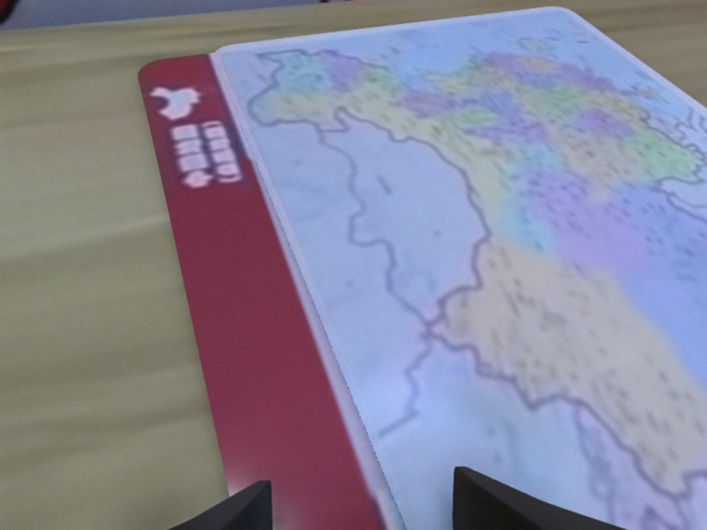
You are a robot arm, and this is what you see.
(1) What is the depth separation between the spot at pixel (652, 384) and the spot at pixel (388, 163), the farther of the two?
Solution: 5.4 centimetres
(2) How far off is the spot at pixel (351, 493) from whoever took this picture?
Solution: 12.4 centimetres
(3) Camera-to-spot at pixel (451, 167) range?
Solution: 20.3 centimetres
(4) Tell me the distance from the viewpoint to the spot at pixel (335, 427).
Solution: 13.5 centimetres
(5) does the camera sit more than 7 centimetres from the spot at pixel (460, 317)
Reply YES or NO.
Solution: YES
(6) How far from the camera would you say the spot at pixel (231, 177) is?
Solution: 19.3 centimetres
